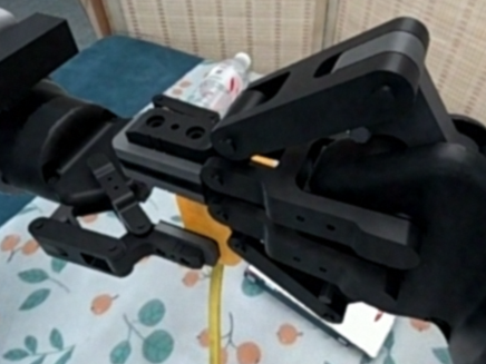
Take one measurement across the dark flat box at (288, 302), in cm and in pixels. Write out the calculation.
True size ≈ 14.5 cm
Edges: (245, 269), (347, 346)
Size in pixels = sqrt((347 - 245)^2 + (346 - 269)^2) = 128 px
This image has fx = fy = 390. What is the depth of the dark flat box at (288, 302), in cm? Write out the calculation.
Distance from the camera = focal length * true size / size in pixels = 390 * 14.5 / 128 = 44.2 cm
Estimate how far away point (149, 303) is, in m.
0.469
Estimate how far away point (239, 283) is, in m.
0.488
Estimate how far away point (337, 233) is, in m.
0.110
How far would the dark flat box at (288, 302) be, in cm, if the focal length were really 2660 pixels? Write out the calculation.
Distance from the camera = focal length * true size / size in pixels = 2660 * 14.5 / 128 = 301.3 cm
